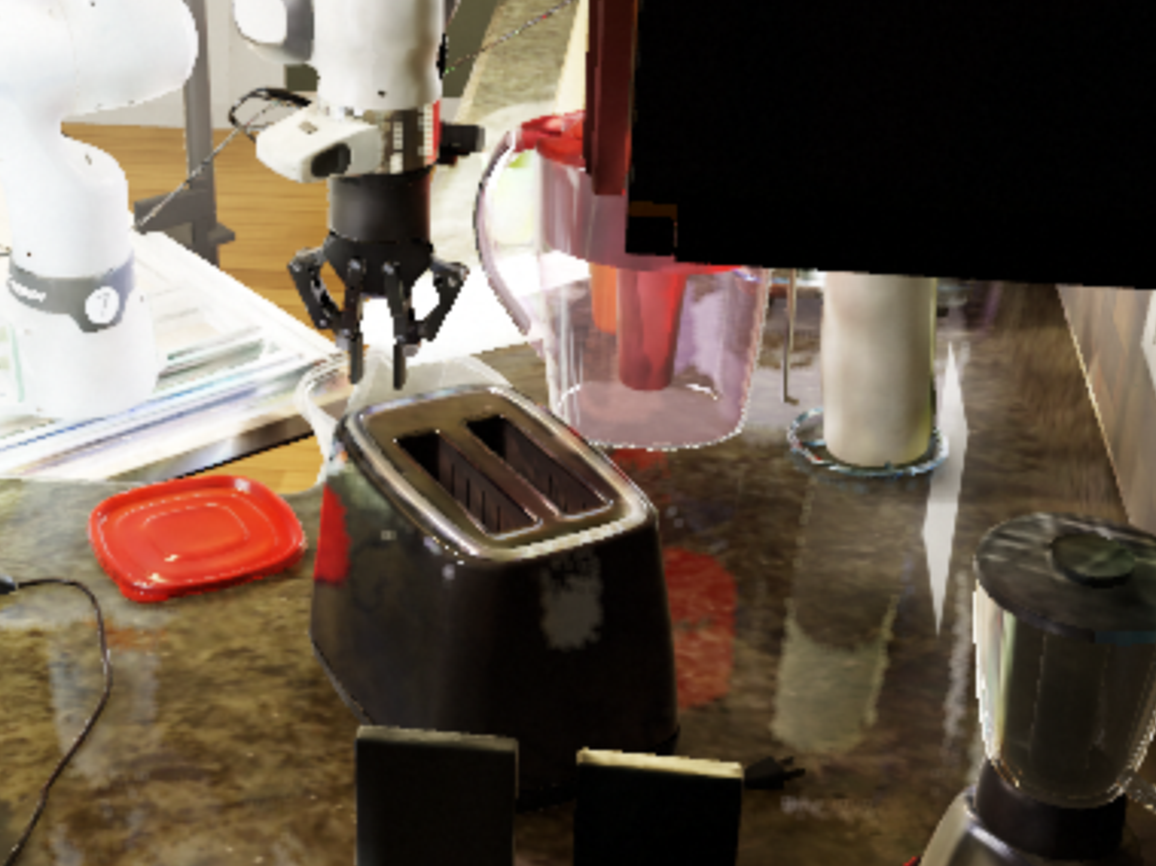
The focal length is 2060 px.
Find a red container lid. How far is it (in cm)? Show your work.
Pixel: (205, 553)
Edge pixels: (95, 555), (295, 515)
Apparent size = sqrt((295 - 95)^2 + (555 - 515)^2) = 204 px
True size ≈ 16.1 cm
Distance = focal length * true size / apparent size = 2060 * 16.1 / 204 = 162.6 cm
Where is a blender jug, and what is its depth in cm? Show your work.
Pixel: (1081, 608)
Edge pixels: (1102, 518), (1109, 801)
Apparent size = sqrt((1109 - 1102)^2 + (801 - 518)^2) = 283 px
True size ≈ 14.1 cm
Distance = focal length * true size / apparent size = 2060 * 14.1 / 283 = 102.6 cm
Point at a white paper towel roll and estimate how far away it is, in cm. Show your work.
Pixel: (870, 355)
Edge pixels: (821, 368), (933, 370)
Apparent size = sqrt((933 - 821)^2 + (370 - 368)^2) = 112 px
True size ≈ 8.7 cm
Distance = focal length * true size / apparent size = 2060 * 8.7 / 112 = 160.0 cm
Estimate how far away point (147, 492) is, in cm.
165.1
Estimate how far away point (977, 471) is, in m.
1.664
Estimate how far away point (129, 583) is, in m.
1.535
